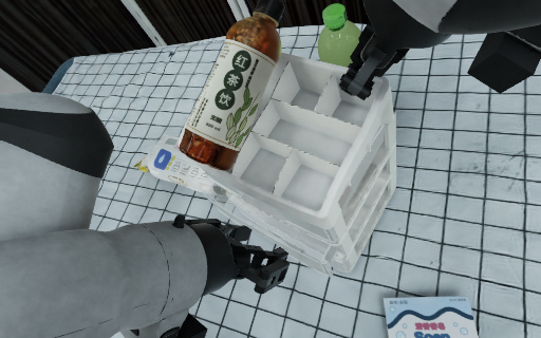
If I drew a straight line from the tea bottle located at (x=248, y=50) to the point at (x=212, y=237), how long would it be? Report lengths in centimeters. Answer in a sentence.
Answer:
The real-world distance between the tea bottle located at (x=248, y=50) and the point at (x=212, y=237) is approximately 19.6 cm.
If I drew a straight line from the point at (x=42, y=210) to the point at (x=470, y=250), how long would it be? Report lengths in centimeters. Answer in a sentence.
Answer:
The real-world distance between the point at (x=42, y=210) and the point at (x=470, y=250) is approximately 49.2 cm.
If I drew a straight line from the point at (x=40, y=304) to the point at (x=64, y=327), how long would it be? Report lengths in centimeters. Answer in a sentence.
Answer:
The real-world distance between the point at (x=40, y=304) and the point at (x=64, y=327) is approximately 2.2 cm.
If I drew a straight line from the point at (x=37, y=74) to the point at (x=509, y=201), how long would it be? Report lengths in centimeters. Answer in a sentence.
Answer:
The real-world distance between the point at (x=37, y=74) and the point at (x=509, y=201) is approximately 139.5 cm.
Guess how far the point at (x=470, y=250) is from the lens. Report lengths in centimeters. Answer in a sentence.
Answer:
Measured from the camera, the point at (x=470, y=250) is 46.0 cm away.
